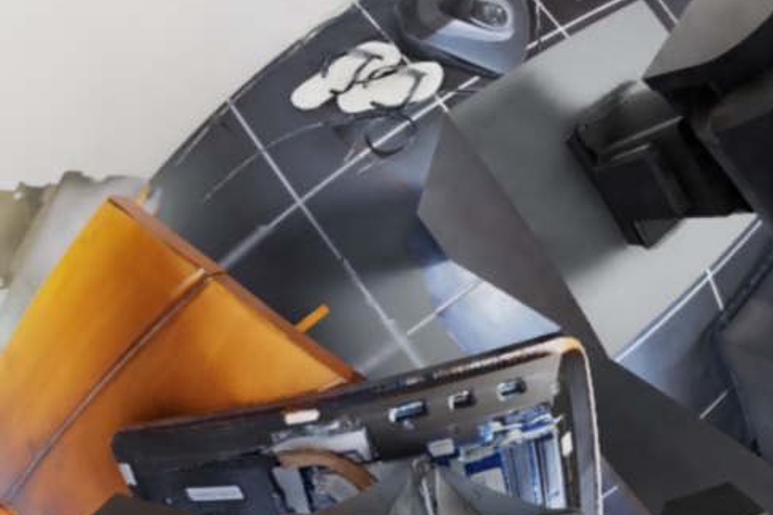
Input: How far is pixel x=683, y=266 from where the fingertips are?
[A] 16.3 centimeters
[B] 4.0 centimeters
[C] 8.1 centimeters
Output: [A] 16.3 centimeters
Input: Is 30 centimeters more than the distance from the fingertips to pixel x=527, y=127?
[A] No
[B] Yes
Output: [B] Yes
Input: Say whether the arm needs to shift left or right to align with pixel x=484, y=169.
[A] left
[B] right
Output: [B] right
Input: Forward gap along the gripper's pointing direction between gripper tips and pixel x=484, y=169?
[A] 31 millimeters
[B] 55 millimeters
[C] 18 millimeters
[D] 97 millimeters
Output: [A] 31 millimeters
